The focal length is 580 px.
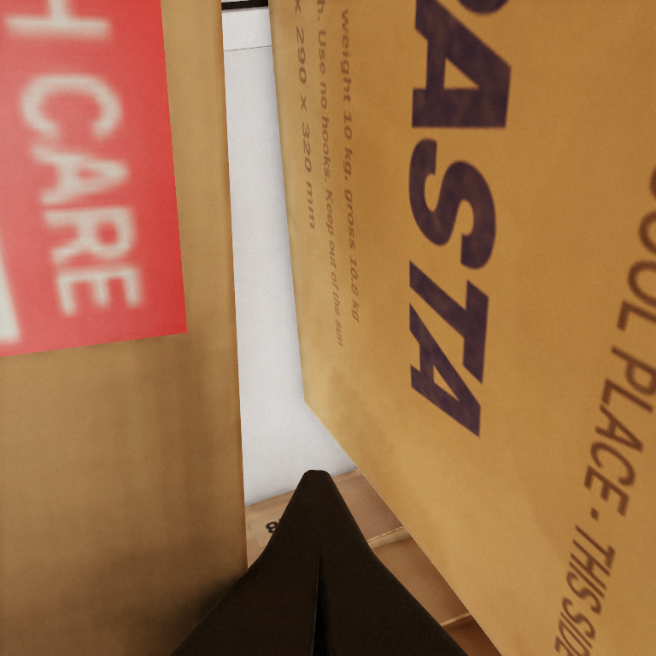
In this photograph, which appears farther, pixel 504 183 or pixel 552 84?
pixel 504 183

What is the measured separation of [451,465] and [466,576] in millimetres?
63

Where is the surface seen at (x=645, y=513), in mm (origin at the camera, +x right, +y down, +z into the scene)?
(81, 48, 148)

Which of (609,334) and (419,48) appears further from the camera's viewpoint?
(419,48)

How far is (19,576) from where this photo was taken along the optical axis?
0.060 metres

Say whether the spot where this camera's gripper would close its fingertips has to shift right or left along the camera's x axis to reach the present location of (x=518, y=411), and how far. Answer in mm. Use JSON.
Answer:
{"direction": "right", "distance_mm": 63}

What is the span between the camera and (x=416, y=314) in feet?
0.746

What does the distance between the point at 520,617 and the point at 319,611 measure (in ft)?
0.614

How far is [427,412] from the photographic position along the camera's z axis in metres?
0.245

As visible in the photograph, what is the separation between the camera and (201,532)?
6.7 cm

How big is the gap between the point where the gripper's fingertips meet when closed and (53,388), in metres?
0.073

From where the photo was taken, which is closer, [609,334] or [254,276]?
[609,334]

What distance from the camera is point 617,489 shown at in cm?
15.5

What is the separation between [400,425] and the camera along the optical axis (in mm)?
277

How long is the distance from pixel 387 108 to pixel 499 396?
4.28 inches

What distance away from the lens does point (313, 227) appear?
1.009 ft

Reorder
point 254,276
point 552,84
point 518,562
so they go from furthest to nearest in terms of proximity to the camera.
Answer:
1. point 254,276
2. point 518,562
3. point 552,84

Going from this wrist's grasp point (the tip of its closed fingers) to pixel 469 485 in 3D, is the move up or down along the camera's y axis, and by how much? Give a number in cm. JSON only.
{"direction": "down", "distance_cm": 3.0}

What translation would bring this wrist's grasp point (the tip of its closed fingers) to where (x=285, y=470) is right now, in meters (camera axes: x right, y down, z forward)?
(-0.030, 0.077, 0.330)

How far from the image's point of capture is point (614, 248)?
0.133 meters

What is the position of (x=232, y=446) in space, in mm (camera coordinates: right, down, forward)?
(-10, 13, 63)

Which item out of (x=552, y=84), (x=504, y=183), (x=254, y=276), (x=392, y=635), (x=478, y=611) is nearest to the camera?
(x=392, y=635)

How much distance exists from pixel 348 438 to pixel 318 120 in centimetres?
18.9

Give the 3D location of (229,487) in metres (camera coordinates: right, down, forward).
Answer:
(-0.011, 0.018, 0.065)

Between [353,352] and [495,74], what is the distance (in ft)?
0.574

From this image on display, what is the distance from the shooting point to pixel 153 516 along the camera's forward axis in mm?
63

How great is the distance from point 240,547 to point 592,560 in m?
0.144
